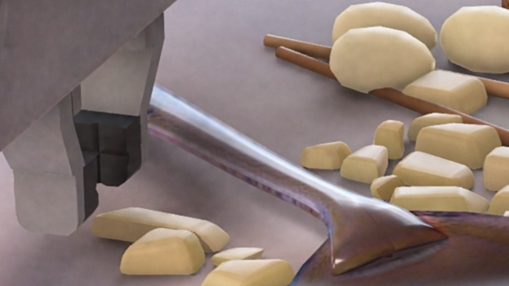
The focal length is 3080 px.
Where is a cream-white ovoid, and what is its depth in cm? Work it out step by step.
Pixel: (395, 50)
Edges: (329, 62), (432, 55)
Size in pixels = sqrt((432 - 329)^2 + (62 - 55)^2) = 103 px
True size: about 3.1 cm
Depth = focal length * true size / size in pixels = 3080 * 3.1 / 103 = 92.7 cm
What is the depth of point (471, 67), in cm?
92.6
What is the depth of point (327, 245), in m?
0.791
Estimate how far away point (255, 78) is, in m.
0.931
